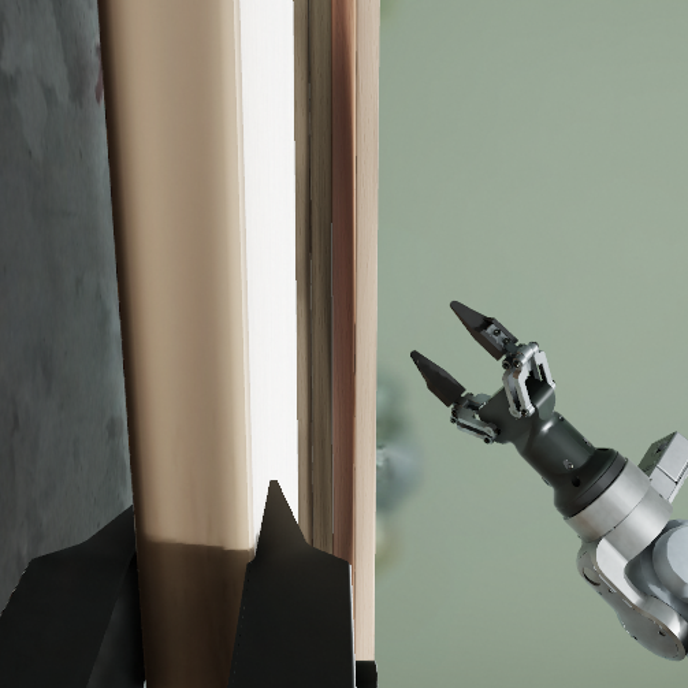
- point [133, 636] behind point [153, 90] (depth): 0.8 inches
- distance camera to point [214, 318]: 3.6 inches
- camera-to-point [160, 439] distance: 3.8 inches
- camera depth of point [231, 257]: 3.6 inches
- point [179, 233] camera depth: 3.5 inches
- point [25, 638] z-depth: 3.5 inches
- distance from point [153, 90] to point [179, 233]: 0.6 inches
